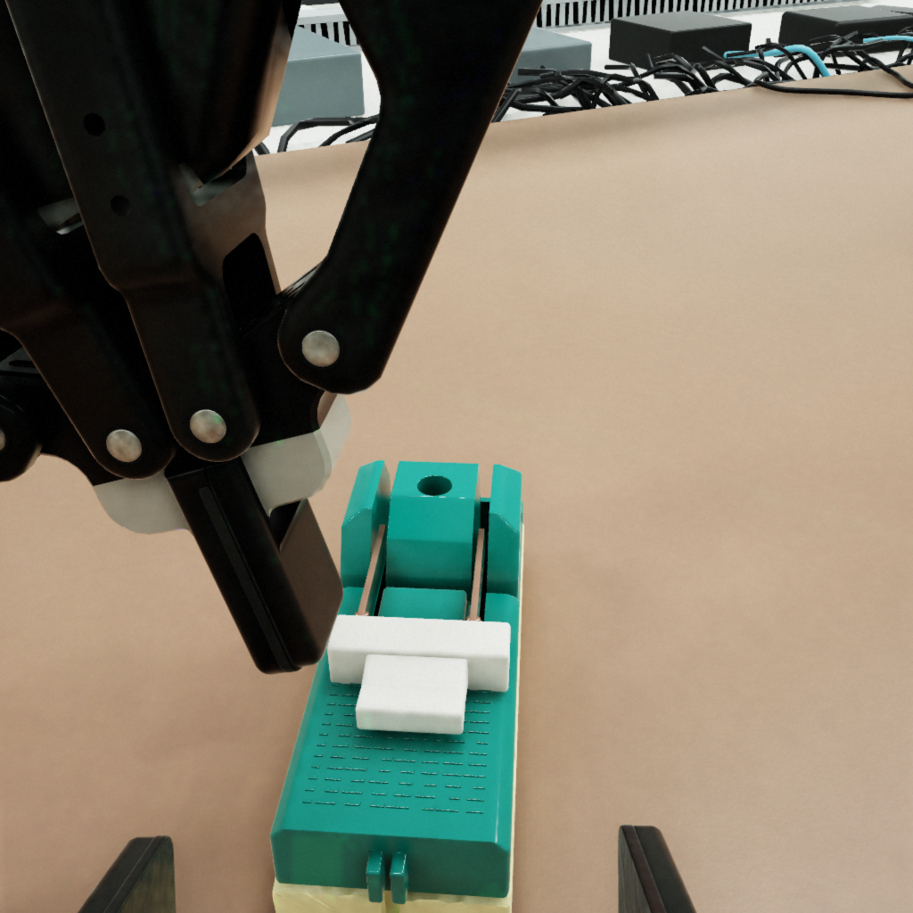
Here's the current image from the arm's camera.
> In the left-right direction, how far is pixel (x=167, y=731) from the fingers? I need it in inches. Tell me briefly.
2.4 in to the left, more or less.
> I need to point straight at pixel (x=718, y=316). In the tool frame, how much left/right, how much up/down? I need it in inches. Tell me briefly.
Move 4.9 in to the right and 4.2 in up.
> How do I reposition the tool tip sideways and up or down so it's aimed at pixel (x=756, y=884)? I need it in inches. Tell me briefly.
Slide 2.8 in to the right and 0.9 in down.
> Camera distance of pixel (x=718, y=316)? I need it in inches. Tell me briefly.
It's about 17.0 in away.
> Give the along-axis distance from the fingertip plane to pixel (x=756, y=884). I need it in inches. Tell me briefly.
1.5 in from the fingertips.
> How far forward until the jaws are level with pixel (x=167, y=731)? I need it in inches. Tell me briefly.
It's 3.0 in.
